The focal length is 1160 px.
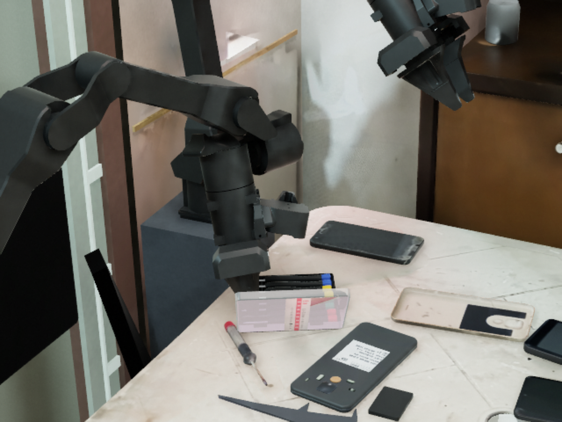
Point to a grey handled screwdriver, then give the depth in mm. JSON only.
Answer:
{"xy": [252, 359], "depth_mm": 1284}

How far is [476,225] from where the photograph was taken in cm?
167.1

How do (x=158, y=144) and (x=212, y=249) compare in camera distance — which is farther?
(x=158, y=144)

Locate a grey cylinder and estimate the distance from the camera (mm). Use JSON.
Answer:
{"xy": [508, 28], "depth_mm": 1665}

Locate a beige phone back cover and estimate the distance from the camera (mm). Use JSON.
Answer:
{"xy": [485, 312], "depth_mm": 1381}

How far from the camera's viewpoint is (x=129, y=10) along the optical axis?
63.62 inches

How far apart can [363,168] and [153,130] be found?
579 mm

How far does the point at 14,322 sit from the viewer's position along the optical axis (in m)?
1.489

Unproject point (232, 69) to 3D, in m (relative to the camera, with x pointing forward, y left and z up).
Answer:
(1.904, 0.080, 0.232)

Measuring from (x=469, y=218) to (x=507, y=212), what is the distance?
60 millimetres

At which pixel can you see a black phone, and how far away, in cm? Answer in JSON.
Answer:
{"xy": [341, 384], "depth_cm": 123.9}

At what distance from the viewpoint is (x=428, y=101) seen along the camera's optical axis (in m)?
1.624

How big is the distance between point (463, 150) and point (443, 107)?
0.068 m

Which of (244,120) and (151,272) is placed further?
(151,272)

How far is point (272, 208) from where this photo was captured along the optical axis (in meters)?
1.321

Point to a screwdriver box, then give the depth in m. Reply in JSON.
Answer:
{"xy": [262, 319], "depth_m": 1.299}

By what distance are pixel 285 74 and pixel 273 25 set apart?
114 millimetres

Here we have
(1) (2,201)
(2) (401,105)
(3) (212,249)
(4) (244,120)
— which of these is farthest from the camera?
(2) (401,105)

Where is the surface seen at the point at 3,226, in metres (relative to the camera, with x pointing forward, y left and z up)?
(1.107, 0.265, -0.015)

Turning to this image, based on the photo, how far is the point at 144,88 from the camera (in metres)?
1.182

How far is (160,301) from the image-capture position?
1658 millimetres

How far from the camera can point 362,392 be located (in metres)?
1.227
